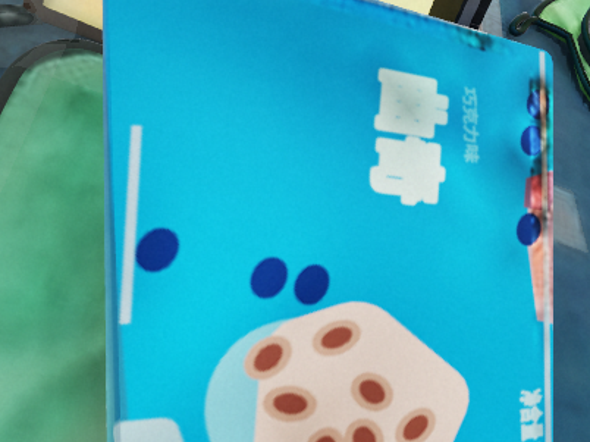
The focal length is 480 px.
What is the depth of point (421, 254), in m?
0.151
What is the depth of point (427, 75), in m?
0.157
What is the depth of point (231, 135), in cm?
13.1
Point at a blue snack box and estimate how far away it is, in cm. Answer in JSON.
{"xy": [306, 290], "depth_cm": 13.6}
